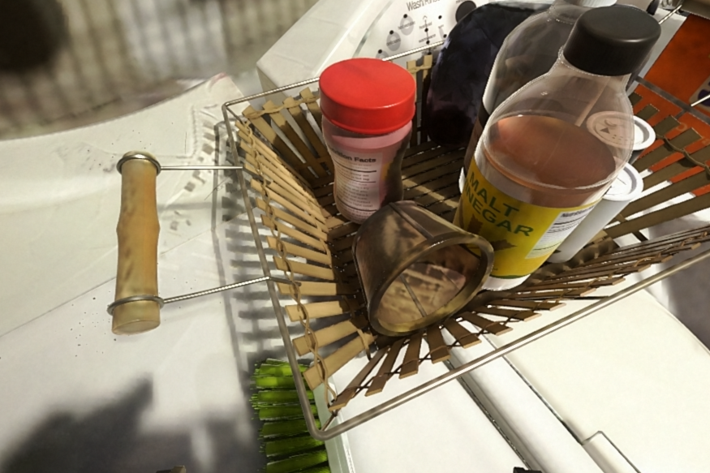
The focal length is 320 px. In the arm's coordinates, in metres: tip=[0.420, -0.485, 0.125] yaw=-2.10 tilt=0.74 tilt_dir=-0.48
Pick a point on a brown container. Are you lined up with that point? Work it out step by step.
Brown container: pixel (419, 253)
Where the gripper would land, going straight down: (361, 454)
Error right in the picture ≈ 0.037 m
Error up in the picture ≈ 0.093 m
Picture right, in the arm's axes = (cos(yaw), sin(yaw)) = (cos(-2.10), sin(-2.10)) = (-0.505, -0.863)
Picture up, in the arm's axes = (-sin(yaw), cos(yaw)) = (0.863, -0.505)
Move = error right · picture right + error up · picture up = 0.037 · (-0.505, -0.863) + 0.093 · (0.863, -0.505) = (0.062, -0.079) m
Target = tip + move = (0.420, -0.485) + (0.062, -0.079) = (0.482, -0.564) m
Length of the move = √(0.062² + (-0.079)²) = 0.100 m
Lined up (within 0.02 m)? 0.100 ≥ 0.02, so no
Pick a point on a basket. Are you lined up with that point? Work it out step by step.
Basket: pixel (144, 317)
Where the gripper would land, going straight down: (361, 454)
Error right in the picture ≈ -0.093 m
Error up in the picture ≈ 0.050 m
Picture right, in the arm's axes = (cos(yaw), sin(yaw)) = (cos(-2.10), sin(-2.10)) = (-0.505, -0.863)
Picture up, in the arm's axes = (-sin(yaw), cos(yaw)) = (0.863, -0.505)
Move = error right · picture right + error up · picture up = -0.093 · (-0.505, -0.863) + 0.050 · (0.863, -0.505) = (0.090, 0.055) m
Target = tip + move = (0.420, -0.485) + (0.090, 0.055) = (0.510, -0.430) m
Length of the move = √(0.090² + 0.055²) = 0.105 m
Lined up (within 0.02 m)? 0.105 ≥ 0.02, so no
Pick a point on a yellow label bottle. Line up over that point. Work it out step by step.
Yellow label bottle: pixel (551, 188)
Where the gripper would land, going straight down: (361, 454)
Error right in the picture ≈ 0.096 m
Error up in the picture ≈ 0.105 m
Picture right, in the arm's axes = (cos(yaw), sin(yaw)) = (cos(-2.10), sin(-2.10)) = (-0.505, -0.863)
Picture up, in the arm's axes = (-sin(yaw), cos(yaw)) = (0.863, -0.505)
Move = error right · picture right + error up · picture up = 0.096 · (-0.505, -0.863) + 0.105 · (0.863, -0.505) = (0.042, -0.136) m
Target = tip + move = (0.420, -0.485) + (0.042, -0.136) = (0.462, -0.621) m
Length of the move = √(0.042² + (-0.136)²) = 0.142 m
Lined up before moving (within 0.02 m)? 0.142 ≥ 0.02, so no
